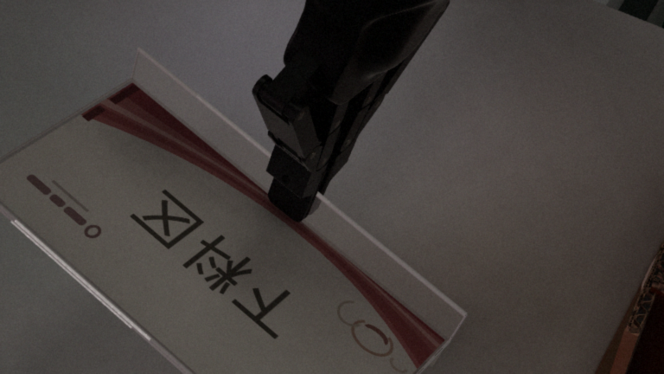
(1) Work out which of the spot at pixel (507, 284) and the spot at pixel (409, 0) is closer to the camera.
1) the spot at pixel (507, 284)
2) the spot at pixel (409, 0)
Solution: 2
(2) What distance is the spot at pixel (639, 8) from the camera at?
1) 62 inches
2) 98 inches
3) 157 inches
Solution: 1
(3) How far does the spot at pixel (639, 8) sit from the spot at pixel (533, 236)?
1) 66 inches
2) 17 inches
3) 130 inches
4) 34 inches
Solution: 4
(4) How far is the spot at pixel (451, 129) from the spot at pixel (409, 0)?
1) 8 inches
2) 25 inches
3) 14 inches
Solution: 3
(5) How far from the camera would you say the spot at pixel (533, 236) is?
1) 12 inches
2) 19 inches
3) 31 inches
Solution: 3
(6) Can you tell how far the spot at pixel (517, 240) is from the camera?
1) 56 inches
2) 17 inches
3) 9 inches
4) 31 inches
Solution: 4
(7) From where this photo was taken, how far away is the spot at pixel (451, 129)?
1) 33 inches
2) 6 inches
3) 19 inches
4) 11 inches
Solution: 1
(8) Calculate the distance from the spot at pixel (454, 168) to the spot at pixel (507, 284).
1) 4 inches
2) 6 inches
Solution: 1
